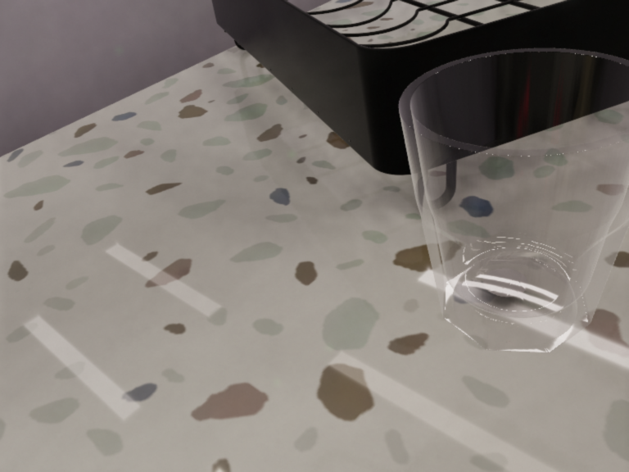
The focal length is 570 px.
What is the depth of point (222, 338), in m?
0.196
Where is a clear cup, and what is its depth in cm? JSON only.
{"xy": [505, 252], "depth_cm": 14.2}
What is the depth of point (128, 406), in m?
0.178
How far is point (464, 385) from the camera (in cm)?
16.5
